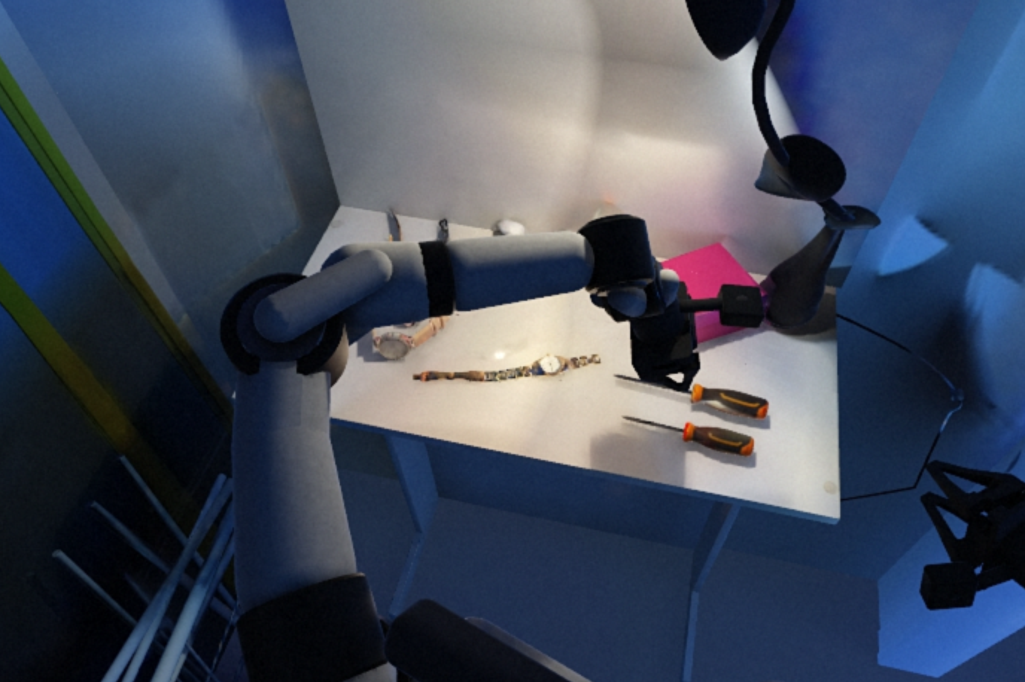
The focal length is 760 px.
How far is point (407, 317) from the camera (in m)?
0.612
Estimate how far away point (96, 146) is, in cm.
127.4
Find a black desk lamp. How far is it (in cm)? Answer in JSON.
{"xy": [800, 174], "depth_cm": 83.4}
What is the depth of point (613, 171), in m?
1.042
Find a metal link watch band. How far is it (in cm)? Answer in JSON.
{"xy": [562, 364], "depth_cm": 102.2}
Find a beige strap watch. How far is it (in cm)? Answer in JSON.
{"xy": [388, 347], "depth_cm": 101.1}
